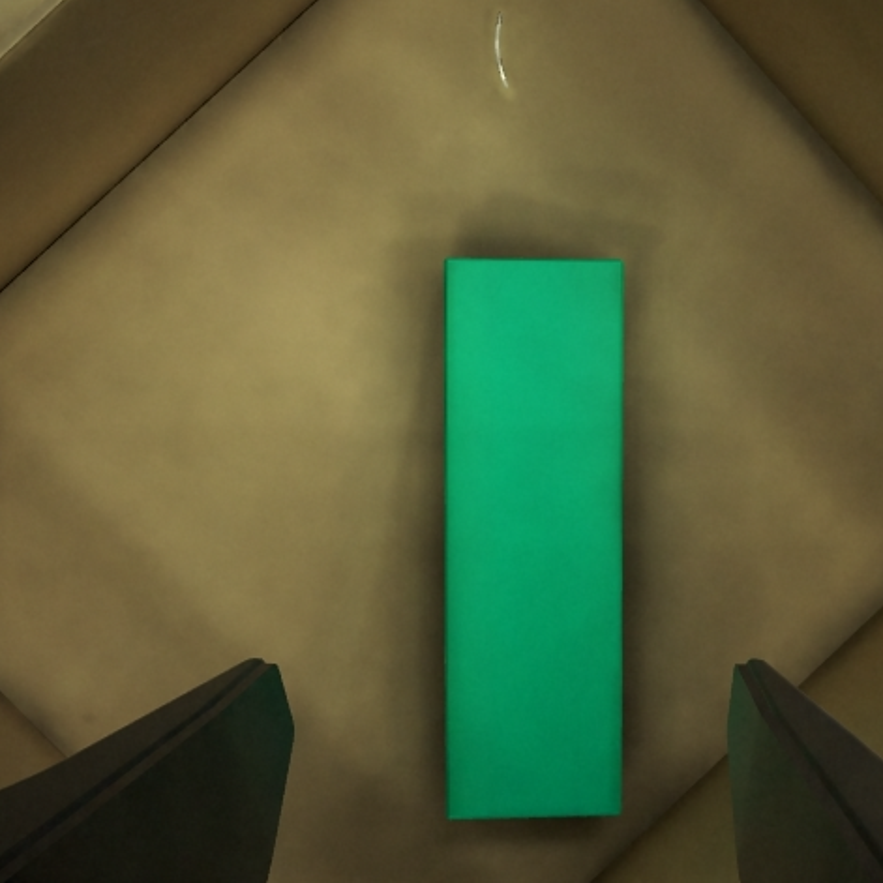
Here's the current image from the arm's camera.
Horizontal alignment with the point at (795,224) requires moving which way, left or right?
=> Right, judging by the image.
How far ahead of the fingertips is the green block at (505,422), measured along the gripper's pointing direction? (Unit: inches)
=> Looks like 3.2 in.
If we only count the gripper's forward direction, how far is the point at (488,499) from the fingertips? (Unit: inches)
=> Close to 2.9 in.
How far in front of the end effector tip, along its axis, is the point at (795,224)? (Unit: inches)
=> Approx. 4.6 in.
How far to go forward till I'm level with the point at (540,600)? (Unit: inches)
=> The point at (540,600) is 2.5 in ahead.
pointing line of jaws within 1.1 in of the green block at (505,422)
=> no
